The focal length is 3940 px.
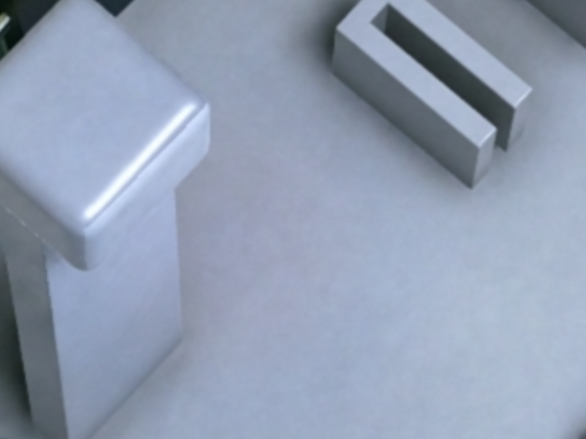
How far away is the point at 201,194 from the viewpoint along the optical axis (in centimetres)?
73.0

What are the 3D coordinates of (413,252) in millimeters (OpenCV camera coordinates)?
(22, 6, 727)

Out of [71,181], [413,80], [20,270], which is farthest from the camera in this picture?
[413,80]

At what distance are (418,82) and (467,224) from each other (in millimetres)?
32

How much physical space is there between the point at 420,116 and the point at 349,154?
0.77 inches

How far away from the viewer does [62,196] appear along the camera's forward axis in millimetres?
584

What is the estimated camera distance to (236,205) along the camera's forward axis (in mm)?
730

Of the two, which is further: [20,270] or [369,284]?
[369,284]

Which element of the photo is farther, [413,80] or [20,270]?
[413,80]

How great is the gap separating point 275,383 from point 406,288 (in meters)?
0.030

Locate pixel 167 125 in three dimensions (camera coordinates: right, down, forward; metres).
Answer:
(-0.019, -0.014, 0.587)

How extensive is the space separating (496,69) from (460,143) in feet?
0.049

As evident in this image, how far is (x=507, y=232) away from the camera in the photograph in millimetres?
728

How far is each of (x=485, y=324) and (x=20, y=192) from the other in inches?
6.18

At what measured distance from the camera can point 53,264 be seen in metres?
0.616

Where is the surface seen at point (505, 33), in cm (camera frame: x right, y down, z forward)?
(4.0, -3.5, 74.1)

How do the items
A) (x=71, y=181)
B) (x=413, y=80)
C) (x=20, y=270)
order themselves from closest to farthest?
(x=71, y=181)
(x=20, y=270)
(x=413, y=80)

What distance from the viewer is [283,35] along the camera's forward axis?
2.431 feet

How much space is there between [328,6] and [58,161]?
0.166m

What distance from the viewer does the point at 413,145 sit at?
0.734 m

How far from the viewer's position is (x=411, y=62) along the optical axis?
715mm

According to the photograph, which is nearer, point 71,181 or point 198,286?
point 71,181

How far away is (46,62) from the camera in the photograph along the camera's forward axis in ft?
1.936
